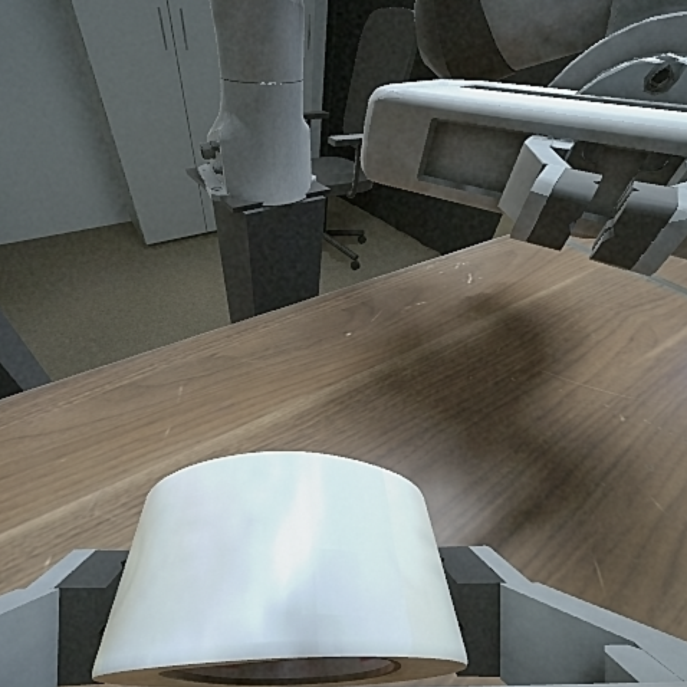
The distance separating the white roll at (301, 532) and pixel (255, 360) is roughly 24 cm.
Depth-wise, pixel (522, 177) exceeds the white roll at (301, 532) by 8 cm.
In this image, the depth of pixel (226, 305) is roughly 177 cm.
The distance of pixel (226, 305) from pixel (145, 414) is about 165 cm.
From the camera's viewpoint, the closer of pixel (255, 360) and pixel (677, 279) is pixel (255, 360).
